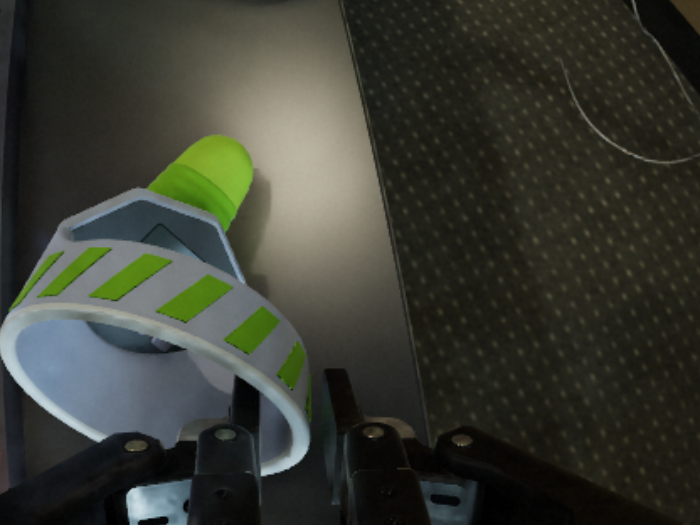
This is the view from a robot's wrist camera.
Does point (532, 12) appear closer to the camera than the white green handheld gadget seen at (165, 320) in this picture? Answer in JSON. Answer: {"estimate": false}
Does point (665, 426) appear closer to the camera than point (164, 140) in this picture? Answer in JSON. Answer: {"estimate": false}
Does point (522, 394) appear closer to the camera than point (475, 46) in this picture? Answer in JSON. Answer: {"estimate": true}
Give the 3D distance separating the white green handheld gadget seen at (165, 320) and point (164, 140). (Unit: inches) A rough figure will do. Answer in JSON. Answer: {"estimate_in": 6}
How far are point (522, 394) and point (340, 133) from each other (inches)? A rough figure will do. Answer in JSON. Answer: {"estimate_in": 30}
